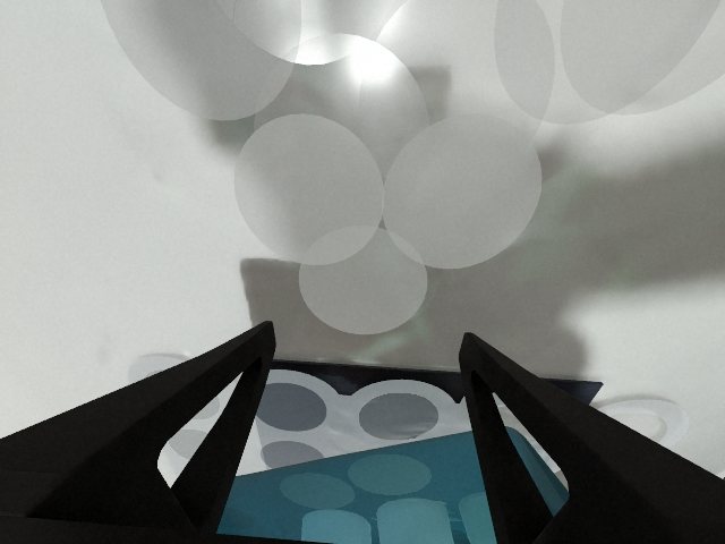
The black board at 334,375 — depth (metres)? Format: JSON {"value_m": 0.167}
Roughly how much farther back than point 209,380 is the loose clear disc at 363,299 (metres)? Format: JSON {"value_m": 0.066}
Pick the nearer of point 195,398 and point 628,492. Format: JSON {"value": "point 628,492"}
Has point 250,370 got more than 0.19 meters of space between it and the camera? Format: JSON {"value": false}
Which sits closer to the camera, point 500,517 or point 471,351, in this frame? Format: JSON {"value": "point 500,517"}
Give me the depth of point 499,452. Give it in metres. Format: JSON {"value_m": 0.087}
